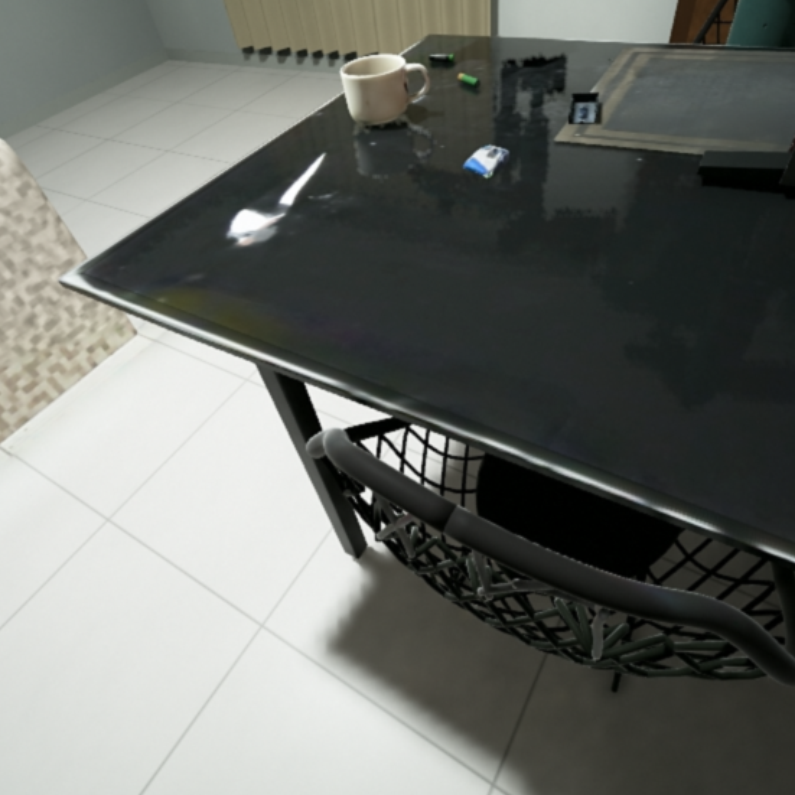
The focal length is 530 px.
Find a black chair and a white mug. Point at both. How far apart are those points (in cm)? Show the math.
Black chair: pixel (593, 556), depth ≈ 66.0 cm
White mug: pixel (384, 80), depth ≈ 68.0 cm
Difference across the image ≈ 66.4 cm
Depth difference = 68.0 - 66.0 = 2.0 cm
Straight-line distance = √(difference across the image² + depth difference²) = √(66.4² + 2.0²) = 66.4 cm
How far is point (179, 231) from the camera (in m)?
0.613
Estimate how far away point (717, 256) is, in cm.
46.4
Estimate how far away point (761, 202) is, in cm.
50.6
